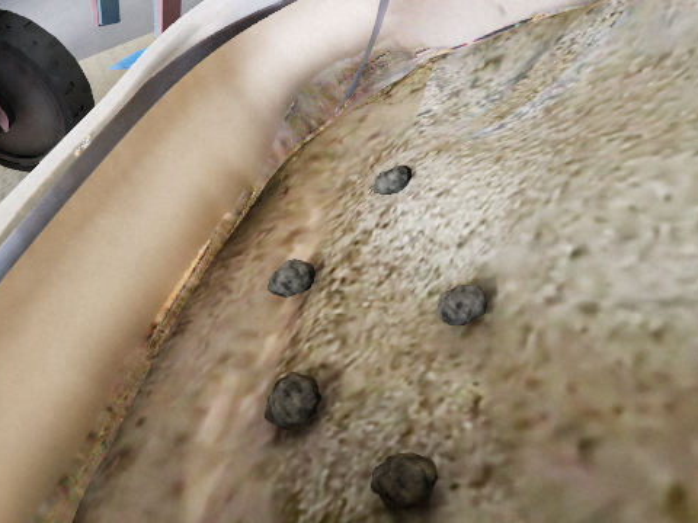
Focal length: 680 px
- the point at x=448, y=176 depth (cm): 34.8
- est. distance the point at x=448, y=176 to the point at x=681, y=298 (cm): 13.5
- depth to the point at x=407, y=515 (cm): 22.7
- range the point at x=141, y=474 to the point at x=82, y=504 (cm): 3.0
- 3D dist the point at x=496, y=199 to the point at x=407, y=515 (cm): 15.0
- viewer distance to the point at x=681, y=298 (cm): 24.4
